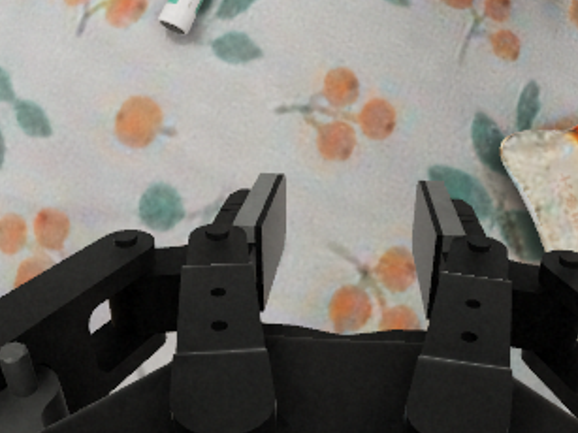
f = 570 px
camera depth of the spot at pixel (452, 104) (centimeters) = 27.2
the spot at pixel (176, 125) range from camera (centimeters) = 27.1
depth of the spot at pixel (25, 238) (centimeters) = 27.1
